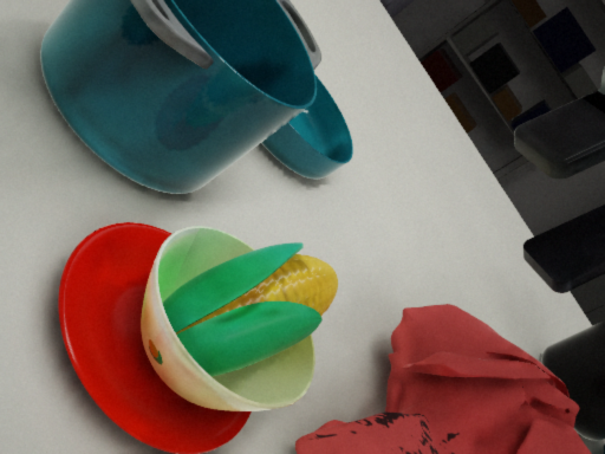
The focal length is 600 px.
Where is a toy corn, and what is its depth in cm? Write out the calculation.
Position in the image: (251, 323)
Edges: (233, 259), (279, 352)
Apparent span = sqrt((279 - 233)^2 + (352 - 259)^2) = 104 px
Real span: about 4.0 cm
Depth = focal length * real span / apparent span = 600 * 4.0 / 104 = 23.1 cm
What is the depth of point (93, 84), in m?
0.26
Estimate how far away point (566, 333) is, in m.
0.84
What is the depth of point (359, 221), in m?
0.48
